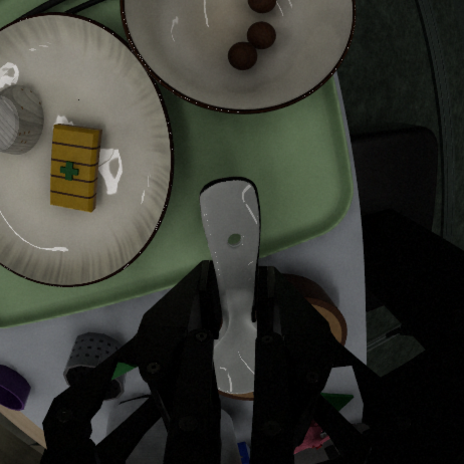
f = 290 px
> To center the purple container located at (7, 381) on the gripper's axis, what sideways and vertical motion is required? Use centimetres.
left by 27 / down by 19
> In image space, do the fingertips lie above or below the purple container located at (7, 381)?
above
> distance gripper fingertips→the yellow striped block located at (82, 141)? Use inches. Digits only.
5
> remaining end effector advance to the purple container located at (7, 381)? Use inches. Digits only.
1
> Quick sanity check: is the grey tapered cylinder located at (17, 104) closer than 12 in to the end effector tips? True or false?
true
